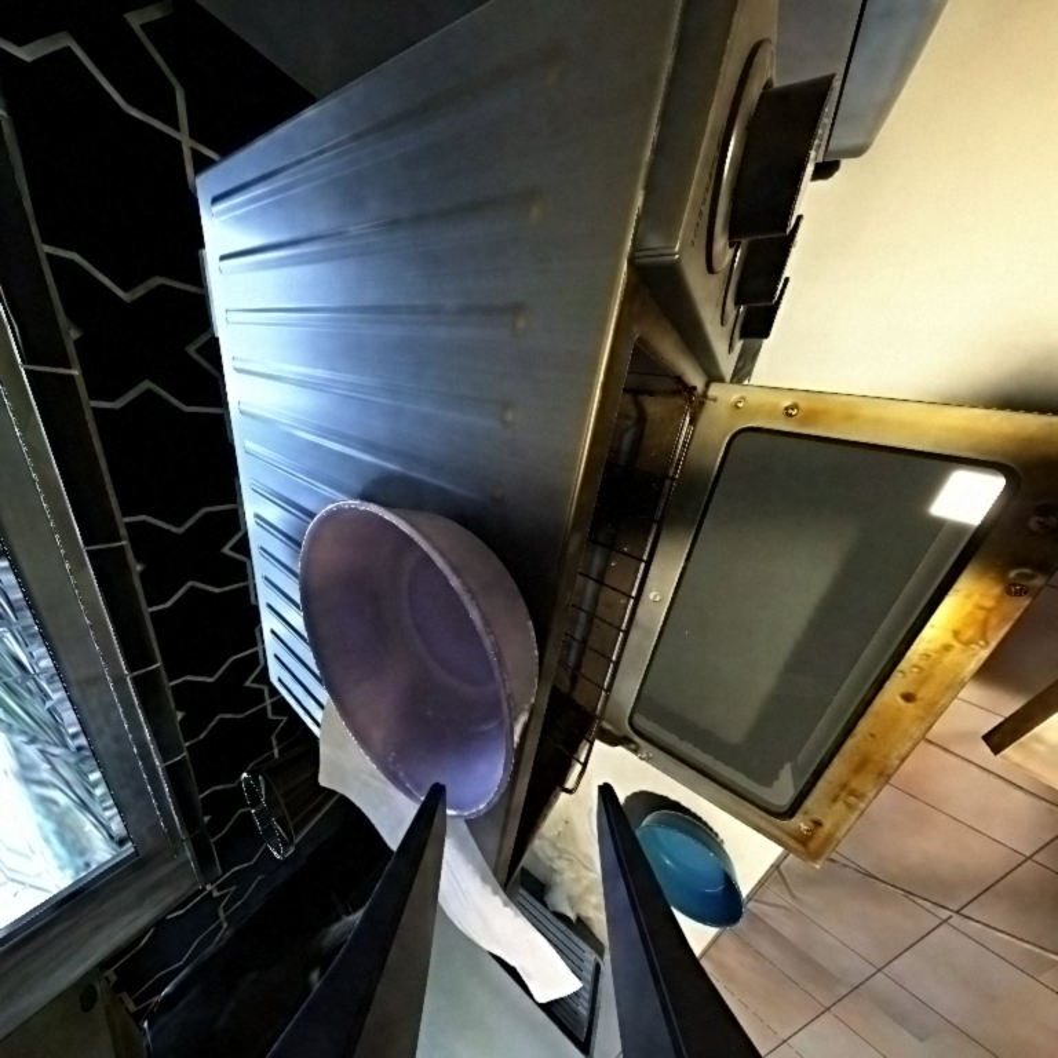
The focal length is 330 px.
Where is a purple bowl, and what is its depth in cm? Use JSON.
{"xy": [448, 644], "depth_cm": 15.3}
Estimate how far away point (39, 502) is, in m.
0.32
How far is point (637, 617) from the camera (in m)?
0.30
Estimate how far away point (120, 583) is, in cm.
33.0
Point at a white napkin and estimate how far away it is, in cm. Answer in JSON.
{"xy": [460, 882], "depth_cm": 18.5}
